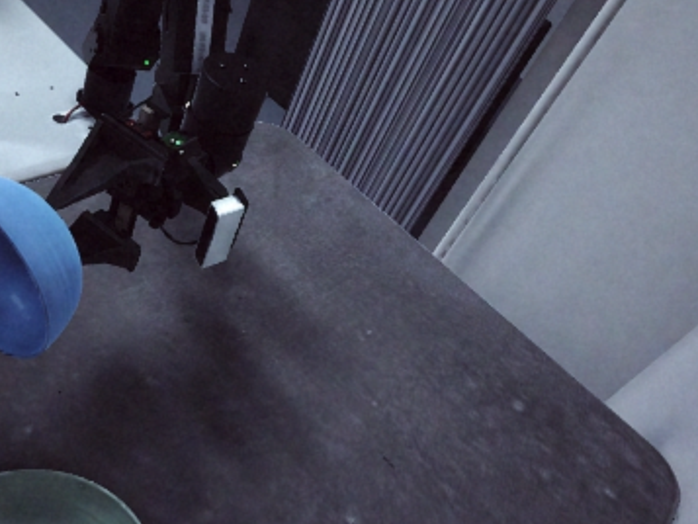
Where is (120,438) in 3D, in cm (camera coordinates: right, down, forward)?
(-20.1, 15.4, 54.2)

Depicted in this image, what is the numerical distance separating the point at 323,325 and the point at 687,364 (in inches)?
33.85

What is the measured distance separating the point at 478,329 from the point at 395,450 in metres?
0.24

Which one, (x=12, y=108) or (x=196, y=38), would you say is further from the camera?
(x=12, y=108)

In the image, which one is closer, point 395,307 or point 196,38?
point 196,38

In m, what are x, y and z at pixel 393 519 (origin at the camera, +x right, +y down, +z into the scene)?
(0.040, 0.239, 0.598)

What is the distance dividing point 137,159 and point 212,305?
0.852 ft

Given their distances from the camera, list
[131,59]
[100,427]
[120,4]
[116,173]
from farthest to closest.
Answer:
[131,59], [120,4], [100,427], [116,173]

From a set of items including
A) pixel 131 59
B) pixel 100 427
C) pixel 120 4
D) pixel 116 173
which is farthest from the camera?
pixel 131 59

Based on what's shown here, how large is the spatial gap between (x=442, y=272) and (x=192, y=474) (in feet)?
1.53

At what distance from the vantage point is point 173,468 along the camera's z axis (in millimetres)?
544

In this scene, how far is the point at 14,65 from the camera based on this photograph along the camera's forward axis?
0.82 m

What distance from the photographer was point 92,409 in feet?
1.80

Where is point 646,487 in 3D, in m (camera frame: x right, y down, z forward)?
(0.344, 0.261, 0.758)

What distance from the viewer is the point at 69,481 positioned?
479mm

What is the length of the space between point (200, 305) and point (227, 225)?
199mm

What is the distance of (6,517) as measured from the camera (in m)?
0.46

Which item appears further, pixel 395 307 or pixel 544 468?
pixel 395 307

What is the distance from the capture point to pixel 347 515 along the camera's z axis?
0.58 m

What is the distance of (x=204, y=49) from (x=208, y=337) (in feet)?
0.95

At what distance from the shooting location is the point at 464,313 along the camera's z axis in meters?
0.84

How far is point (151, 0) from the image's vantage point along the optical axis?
2.246 feet

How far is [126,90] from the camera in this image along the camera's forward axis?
2.612ft
